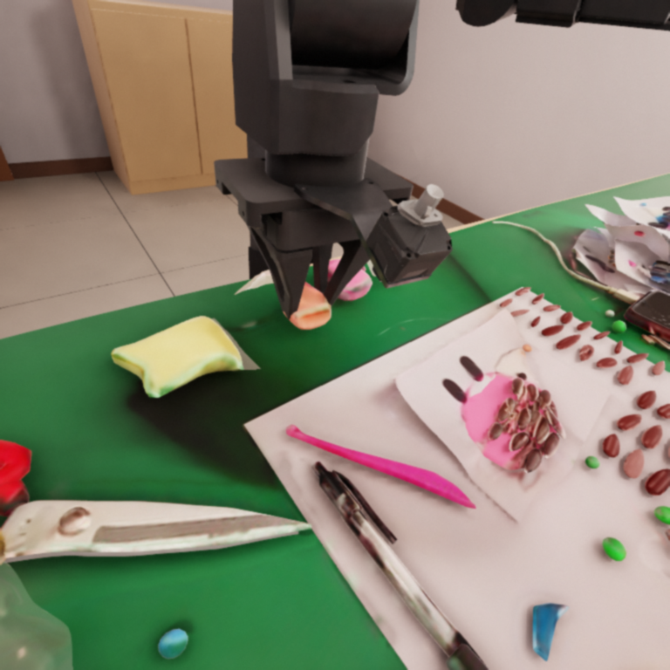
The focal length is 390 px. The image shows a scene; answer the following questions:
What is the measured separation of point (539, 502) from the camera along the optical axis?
210 mm

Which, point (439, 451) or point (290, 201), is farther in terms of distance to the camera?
point (439, 451)

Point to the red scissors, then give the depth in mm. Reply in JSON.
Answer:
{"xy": [59, 526], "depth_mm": 159}

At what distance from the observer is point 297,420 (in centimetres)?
23.2

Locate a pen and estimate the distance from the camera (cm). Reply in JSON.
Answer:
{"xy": [437, 623], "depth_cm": 15.6}

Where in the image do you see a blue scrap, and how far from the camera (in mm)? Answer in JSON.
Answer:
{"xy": [548, 621], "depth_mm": 163}

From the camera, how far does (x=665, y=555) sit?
0.196 meters

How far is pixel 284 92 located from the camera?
0.166 m

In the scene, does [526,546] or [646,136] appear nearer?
[526,546]

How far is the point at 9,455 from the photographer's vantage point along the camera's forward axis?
175 millimetres

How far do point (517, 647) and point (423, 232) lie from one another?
6.87 inches

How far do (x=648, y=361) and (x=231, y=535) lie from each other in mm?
339

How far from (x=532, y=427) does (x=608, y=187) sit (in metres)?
1.981

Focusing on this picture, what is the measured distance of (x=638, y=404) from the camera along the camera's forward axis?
0.271 metres

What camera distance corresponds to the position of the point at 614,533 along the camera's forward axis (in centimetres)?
20.2

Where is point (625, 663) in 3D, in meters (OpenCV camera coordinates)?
(0.119, 0.135, 0.160)

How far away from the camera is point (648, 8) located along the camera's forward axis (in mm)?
481

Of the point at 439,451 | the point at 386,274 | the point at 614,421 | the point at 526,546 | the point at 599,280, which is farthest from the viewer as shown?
the point at 599,280

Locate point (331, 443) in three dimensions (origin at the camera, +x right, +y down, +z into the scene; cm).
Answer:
(-0.2, 6.0, 21.5)

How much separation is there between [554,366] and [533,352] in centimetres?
1.8
